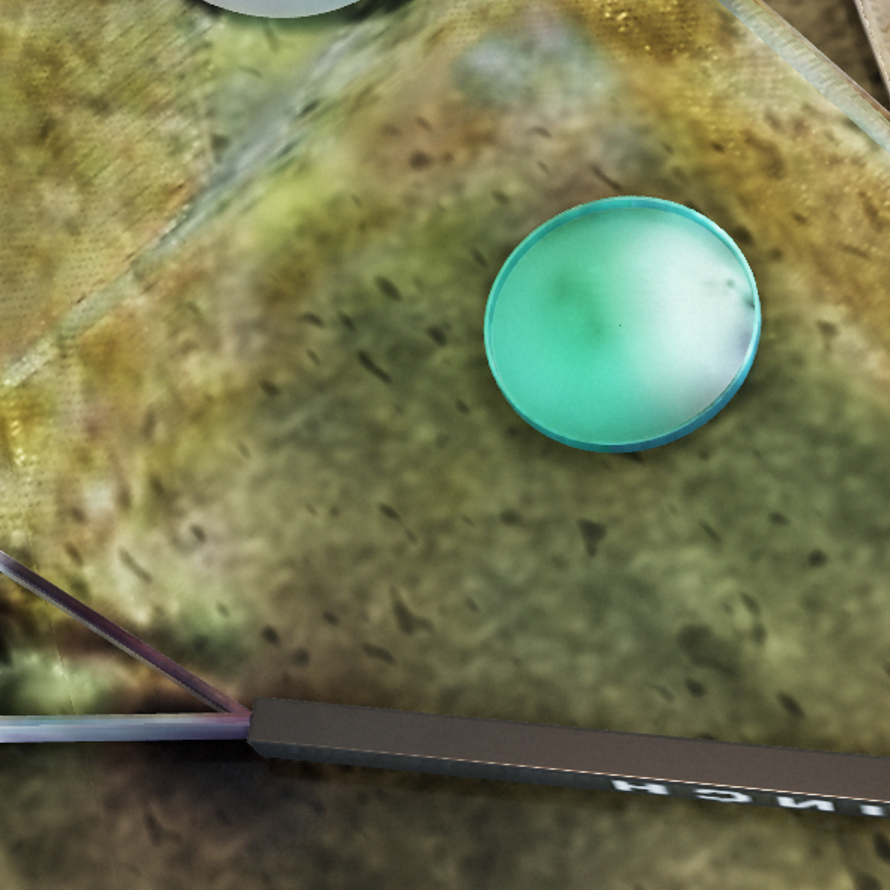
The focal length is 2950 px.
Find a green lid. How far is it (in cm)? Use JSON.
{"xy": [636, 329], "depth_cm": 91.3}
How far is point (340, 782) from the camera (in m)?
0.864
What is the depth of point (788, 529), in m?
0.878
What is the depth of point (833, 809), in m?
0.831
